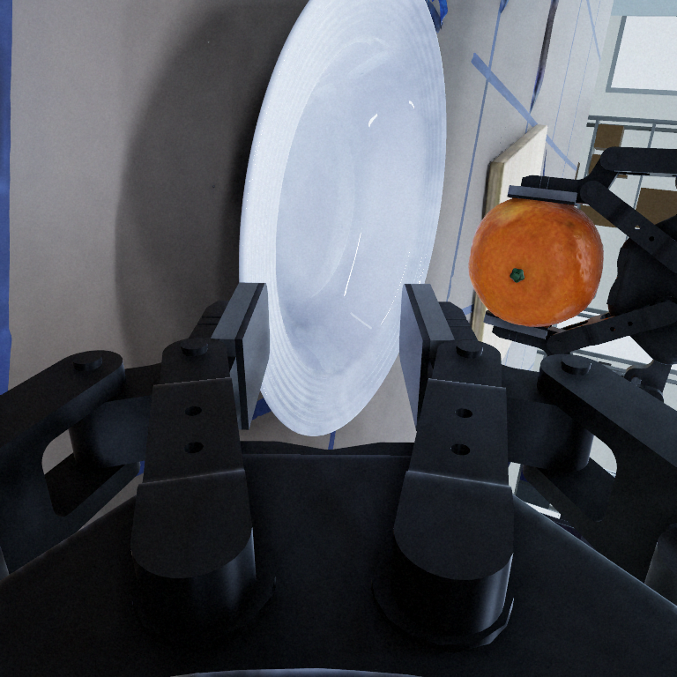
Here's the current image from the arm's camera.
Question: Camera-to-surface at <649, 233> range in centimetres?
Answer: 30.5

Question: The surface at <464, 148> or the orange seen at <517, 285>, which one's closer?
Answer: orange seen at <517, 285>

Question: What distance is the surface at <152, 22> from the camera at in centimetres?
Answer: 19.3

